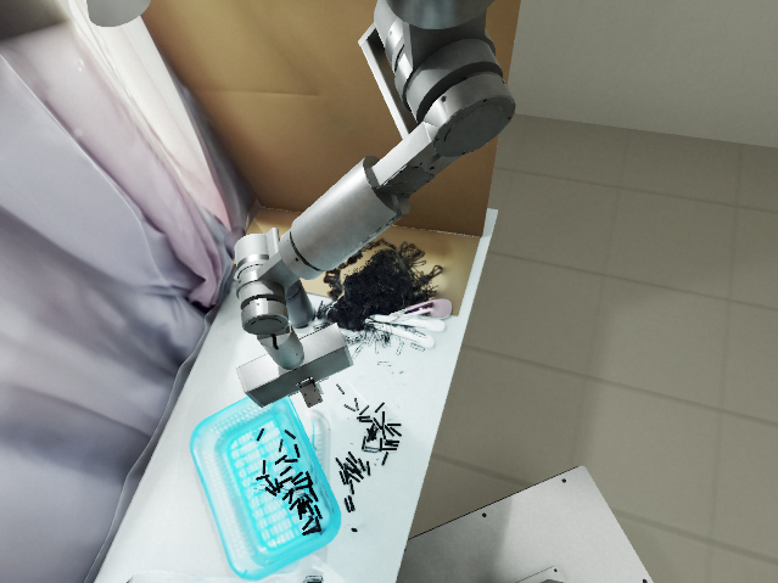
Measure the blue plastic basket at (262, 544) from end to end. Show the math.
Physical size ≈ 29.2 cm
Opposite edges: (226, 407), (295, 562)
Size in pixels = √((295 - 226)² + (562 - 407)²) = 170 px
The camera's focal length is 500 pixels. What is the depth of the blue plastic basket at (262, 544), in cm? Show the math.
Distance from the camera = focal length × physical size / size in pixels = 500 × 29.2 / 170 = 85.9 cm
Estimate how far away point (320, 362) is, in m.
0.734
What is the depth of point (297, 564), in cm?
83.3
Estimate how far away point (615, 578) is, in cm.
105.8
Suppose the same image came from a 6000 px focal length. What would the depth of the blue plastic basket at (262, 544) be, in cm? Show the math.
Distance from the camera = focal length × physical size / size in pixels = 6000 × 29.2 / 170 = 1030.6 cm
